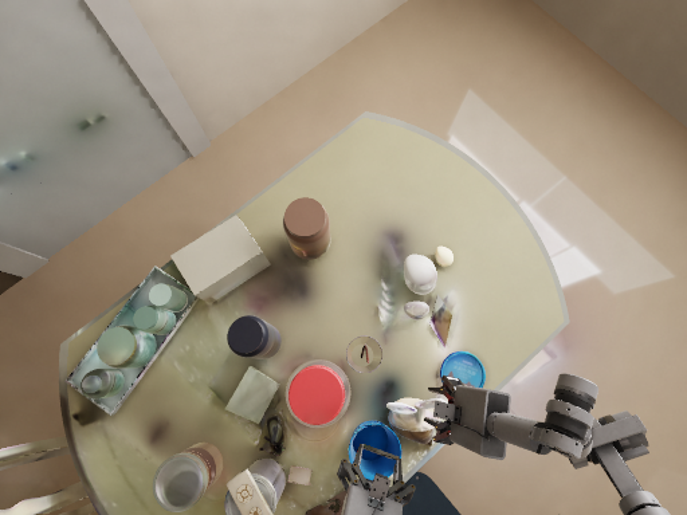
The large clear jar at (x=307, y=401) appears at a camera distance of 845 mm.
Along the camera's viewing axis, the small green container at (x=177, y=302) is 1026 mm out.
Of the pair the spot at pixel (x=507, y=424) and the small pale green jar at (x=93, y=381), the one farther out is the small pale green jar at (x=93, y=381).
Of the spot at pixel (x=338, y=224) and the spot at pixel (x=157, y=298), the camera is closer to the spot at pixel (x=157, y=298).
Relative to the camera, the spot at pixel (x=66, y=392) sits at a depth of 1035 mm.
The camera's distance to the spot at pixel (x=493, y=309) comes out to 1099 mm.
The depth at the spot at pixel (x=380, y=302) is 1100 mm.
